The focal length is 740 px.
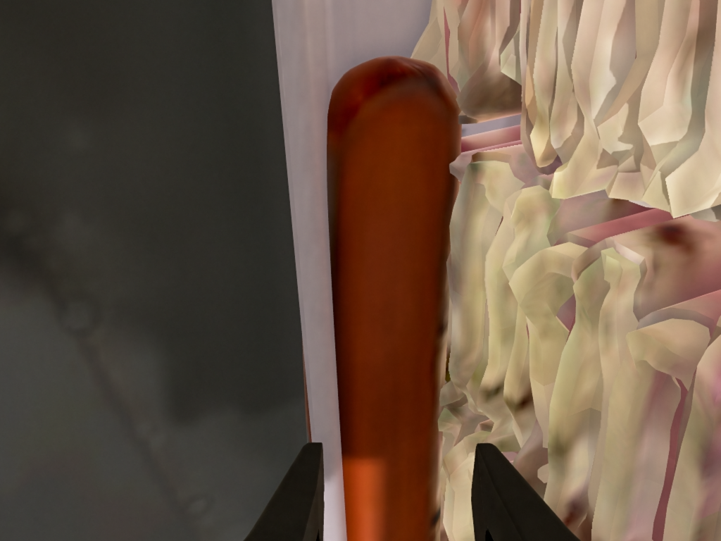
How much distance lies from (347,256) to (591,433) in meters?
0.055

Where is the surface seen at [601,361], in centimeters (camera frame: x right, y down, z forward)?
(3.5, 1.3, 10.7)

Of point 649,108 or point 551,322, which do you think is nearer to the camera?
point 649,108

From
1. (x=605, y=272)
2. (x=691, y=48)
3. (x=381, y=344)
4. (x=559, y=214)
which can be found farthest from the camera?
(x=381, y=344)

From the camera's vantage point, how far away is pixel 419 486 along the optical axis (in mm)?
173

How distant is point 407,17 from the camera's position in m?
0.152

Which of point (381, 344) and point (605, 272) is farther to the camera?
point (381, 344)

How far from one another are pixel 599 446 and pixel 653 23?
0.204 feet

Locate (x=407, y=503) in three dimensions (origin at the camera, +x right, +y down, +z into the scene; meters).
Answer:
(0.011, 0.054, 0.172)

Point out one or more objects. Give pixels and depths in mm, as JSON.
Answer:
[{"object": "orange sausage", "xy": [390, 212], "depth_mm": 140}]

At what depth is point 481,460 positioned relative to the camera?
0.126 m

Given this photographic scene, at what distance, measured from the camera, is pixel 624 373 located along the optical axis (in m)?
0.100

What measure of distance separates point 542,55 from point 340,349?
0.071 meters

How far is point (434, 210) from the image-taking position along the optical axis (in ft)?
0.476

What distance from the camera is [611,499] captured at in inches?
4.27

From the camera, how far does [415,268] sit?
147 millimetres

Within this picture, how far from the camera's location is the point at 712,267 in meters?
0.105

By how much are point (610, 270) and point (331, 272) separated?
0.060m
